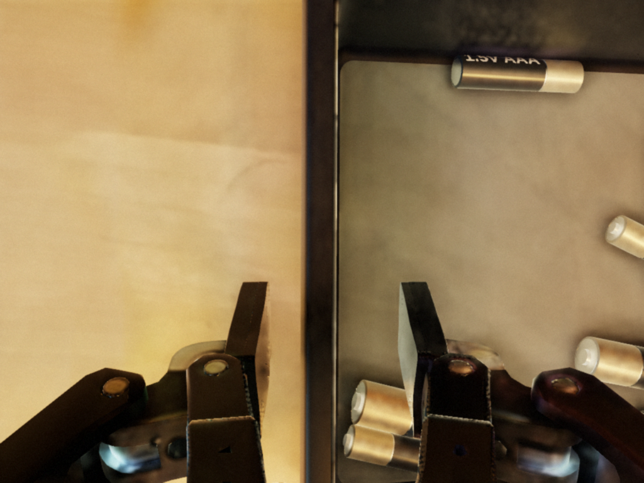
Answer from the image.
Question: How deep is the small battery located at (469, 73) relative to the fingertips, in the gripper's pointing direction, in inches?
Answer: 2.3

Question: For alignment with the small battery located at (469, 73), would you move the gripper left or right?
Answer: right

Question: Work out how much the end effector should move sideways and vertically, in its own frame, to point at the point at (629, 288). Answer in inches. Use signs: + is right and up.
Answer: [4.1, -0.7]

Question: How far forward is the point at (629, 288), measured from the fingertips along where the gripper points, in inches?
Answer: 2.1

